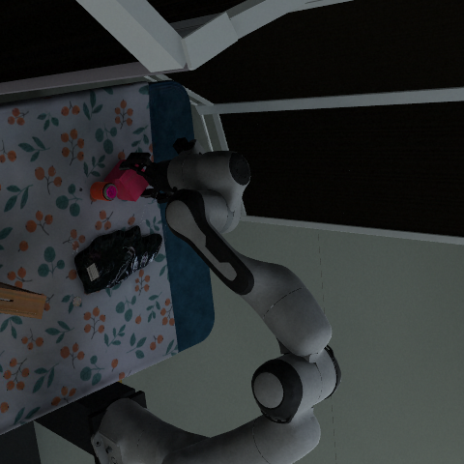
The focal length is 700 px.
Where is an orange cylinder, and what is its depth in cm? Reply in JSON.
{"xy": [101, 190], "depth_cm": 166.2}
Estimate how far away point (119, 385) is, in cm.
188.7
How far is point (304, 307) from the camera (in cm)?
135.0
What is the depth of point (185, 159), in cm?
154.0
